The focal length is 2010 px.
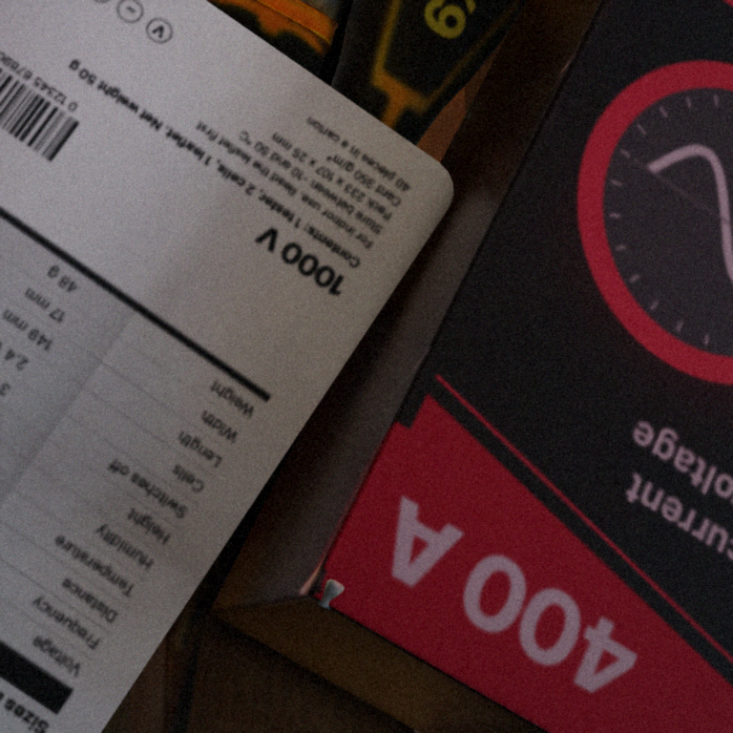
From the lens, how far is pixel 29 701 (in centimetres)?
38.0

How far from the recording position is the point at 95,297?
1.291ft

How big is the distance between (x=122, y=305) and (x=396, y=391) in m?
0.059

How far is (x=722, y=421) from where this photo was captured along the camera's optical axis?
0.395m

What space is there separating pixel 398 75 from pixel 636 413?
93 millimetres

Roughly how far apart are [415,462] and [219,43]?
10.1 cm

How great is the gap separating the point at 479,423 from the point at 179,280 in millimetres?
69

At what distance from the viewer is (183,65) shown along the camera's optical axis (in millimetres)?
407

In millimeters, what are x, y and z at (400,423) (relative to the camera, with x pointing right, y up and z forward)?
(6, -10, 369)

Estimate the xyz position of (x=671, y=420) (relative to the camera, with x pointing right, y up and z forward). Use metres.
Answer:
(0.059, -0.010, 0.391)

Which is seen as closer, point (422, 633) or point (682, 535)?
point (422, 633)

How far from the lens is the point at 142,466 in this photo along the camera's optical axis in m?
0.391

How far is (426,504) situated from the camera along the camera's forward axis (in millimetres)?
368

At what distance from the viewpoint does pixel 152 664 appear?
416 mm

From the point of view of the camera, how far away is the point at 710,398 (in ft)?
1.296

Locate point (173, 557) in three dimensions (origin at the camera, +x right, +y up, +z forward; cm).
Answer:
(-3.8, -3.7, 39.1)

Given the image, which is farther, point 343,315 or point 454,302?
point 343,315

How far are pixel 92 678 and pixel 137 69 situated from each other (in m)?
0.121

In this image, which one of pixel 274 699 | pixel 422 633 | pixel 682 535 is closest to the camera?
pixel 422 633

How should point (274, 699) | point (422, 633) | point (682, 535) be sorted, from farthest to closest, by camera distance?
1. point (274, 699)
2. point (682, 535)
3. point (422, 633)

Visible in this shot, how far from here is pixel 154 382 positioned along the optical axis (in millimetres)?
394

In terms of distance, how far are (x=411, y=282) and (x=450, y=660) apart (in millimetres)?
86
